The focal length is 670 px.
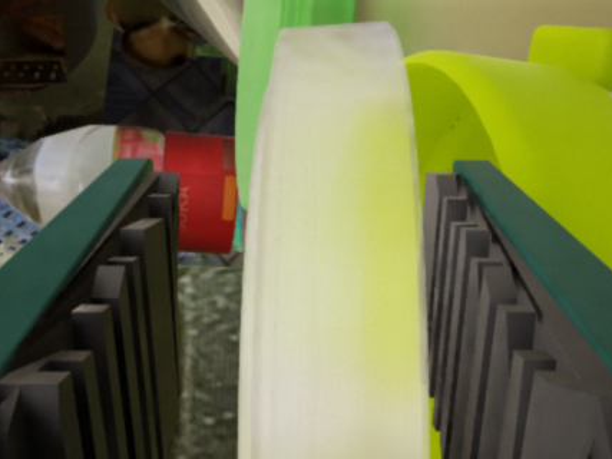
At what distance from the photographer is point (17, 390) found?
0.036 metres

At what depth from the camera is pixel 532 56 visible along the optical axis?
0.128 meters

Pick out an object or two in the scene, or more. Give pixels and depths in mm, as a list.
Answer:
- whitish plastic lid (304,310): 72 mm

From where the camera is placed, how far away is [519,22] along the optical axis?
207mm

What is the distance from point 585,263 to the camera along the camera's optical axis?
0.051m

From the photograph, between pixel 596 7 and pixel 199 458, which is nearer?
pixel 596 7

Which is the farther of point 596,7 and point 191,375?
point 191,375

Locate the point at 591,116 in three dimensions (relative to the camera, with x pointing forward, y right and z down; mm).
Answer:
(96, 40, -16)

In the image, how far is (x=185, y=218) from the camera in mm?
480

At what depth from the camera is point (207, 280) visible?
27.6cm

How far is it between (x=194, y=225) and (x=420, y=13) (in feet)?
1.024

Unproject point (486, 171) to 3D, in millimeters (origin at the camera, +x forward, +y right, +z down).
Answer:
(72, 19, -6)

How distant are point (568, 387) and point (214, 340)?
23.5 centimetres

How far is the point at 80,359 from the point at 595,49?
0.098 meters

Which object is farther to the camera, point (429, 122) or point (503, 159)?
point (429, 122)

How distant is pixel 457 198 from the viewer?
0.211 feet

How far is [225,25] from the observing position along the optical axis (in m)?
0.466

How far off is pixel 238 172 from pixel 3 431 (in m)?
0.249
